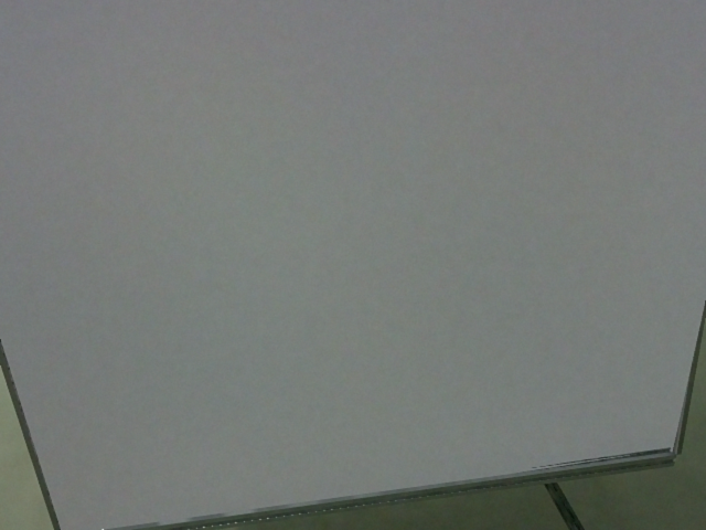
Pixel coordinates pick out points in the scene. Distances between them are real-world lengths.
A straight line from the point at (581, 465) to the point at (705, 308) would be thirty-eight centimetres long.
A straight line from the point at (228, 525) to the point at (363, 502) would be twenty-six centimetres long.
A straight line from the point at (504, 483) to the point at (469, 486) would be eight centimetres long.
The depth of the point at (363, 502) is one hundred twenty-nine centimetres.
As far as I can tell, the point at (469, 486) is one hundred thirty centimetres from the camera.
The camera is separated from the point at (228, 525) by one hundred twenty-six centimetres.
